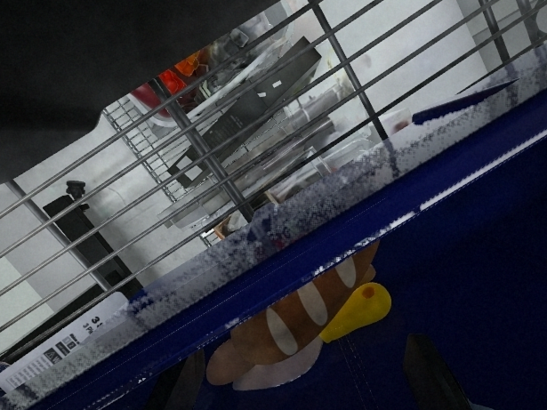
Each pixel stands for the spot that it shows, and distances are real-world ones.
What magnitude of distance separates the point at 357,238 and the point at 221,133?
0.619 metres

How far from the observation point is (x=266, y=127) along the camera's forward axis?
88.2 cm

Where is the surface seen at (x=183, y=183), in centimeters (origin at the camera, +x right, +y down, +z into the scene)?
(-21.4, -5.1, 64.4)

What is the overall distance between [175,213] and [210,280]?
140 mm

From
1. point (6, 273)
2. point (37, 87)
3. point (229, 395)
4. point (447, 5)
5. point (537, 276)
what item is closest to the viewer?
point (37, 87)

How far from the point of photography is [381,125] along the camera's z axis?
0.577 feet

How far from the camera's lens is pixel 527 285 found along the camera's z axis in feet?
0.425

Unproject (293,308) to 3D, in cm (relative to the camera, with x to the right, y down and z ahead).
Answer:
(1.1, 5.3, 13.1)

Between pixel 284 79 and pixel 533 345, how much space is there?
619 mm

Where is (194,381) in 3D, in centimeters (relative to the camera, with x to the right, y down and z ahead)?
(-3.0, 6.8, 10.2)

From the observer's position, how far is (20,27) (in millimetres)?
79

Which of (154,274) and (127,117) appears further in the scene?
(154,274)

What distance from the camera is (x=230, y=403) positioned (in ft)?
0.593

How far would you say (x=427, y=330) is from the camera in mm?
142

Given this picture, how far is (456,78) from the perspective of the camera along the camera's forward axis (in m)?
0.862

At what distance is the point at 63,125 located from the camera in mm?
137

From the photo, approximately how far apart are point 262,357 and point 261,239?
4.63 inches

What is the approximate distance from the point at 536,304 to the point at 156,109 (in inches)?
9.46

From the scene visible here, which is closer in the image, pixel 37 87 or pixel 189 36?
pixel 37 87

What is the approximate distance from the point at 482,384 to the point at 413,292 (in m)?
0.066

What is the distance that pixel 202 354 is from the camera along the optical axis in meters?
0.110

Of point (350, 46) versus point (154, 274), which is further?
point (154, 274)

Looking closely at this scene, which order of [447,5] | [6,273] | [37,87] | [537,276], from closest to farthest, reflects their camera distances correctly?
1. [37,87]
2. [537,276]
3. [447,5]
4. [6,273]
